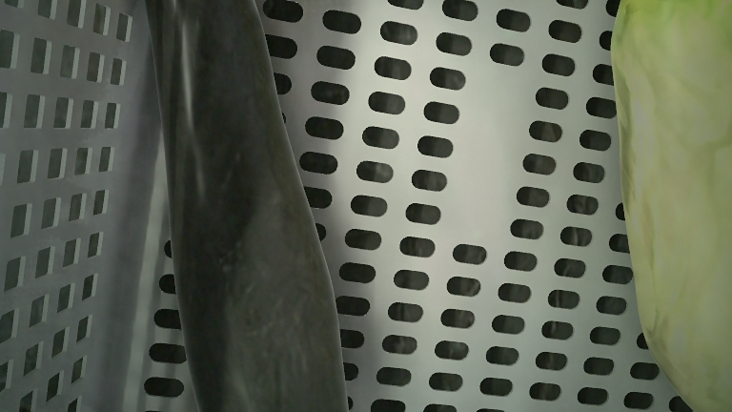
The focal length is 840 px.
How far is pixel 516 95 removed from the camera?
0.235 m

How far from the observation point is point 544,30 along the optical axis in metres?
0.234

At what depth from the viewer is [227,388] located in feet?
0.659

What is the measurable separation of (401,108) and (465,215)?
0.035m

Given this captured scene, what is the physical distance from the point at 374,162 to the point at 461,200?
1.07 inches

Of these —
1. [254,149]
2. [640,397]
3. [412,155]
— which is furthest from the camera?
[640,397]

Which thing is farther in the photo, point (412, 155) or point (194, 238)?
point (412, 155)

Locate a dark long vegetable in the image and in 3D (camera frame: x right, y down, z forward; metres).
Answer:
[251, 257], at (-0.027, 0.012, 0.197)

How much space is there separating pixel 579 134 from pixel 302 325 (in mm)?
99

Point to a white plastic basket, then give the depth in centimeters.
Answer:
(492,116), 23.5 centimeters

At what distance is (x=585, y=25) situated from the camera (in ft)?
0.777

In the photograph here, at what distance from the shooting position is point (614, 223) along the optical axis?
0.247 metres

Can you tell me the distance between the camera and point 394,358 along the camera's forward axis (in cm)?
23.8

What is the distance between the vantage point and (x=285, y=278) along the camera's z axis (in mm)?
200

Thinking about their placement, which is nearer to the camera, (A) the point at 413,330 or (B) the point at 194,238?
(B) the point at 194,238

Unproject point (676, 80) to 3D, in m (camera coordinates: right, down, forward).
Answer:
(0.077, -0.031, 0.208)

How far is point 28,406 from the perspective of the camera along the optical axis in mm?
227

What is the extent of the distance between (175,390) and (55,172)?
69 mm

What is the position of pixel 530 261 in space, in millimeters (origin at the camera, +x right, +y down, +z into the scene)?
(50, 17, 253)
